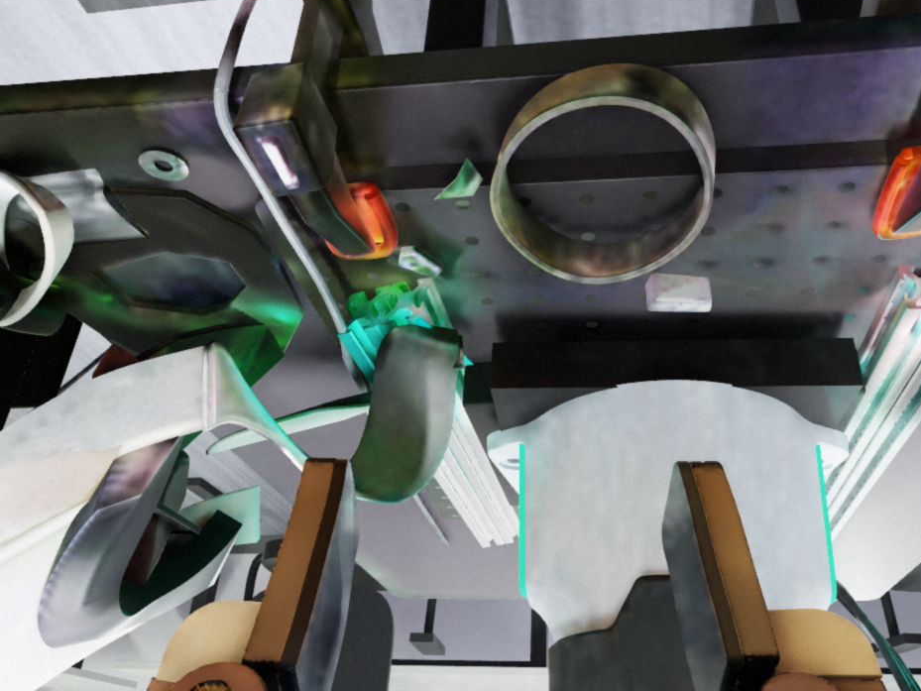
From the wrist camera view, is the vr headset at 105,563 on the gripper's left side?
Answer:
Yes
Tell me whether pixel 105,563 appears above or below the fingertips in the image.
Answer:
Pixel 105,563 appears below the fingertips in the image.
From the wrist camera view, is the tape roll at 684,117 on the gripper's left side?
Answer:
No
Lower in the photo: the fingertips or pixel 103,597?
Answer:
In the photo, pixel 103,597 appears lower than the fingertips.
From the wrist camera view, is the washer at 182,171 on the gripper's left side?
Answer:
Yes
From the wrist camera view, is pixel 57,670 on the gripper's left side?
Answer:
Yes
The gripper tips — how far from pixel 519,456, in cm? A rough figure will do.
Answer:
The gap is 28 centimetres.
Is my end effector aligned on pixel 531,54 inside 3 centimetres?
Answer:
Yes
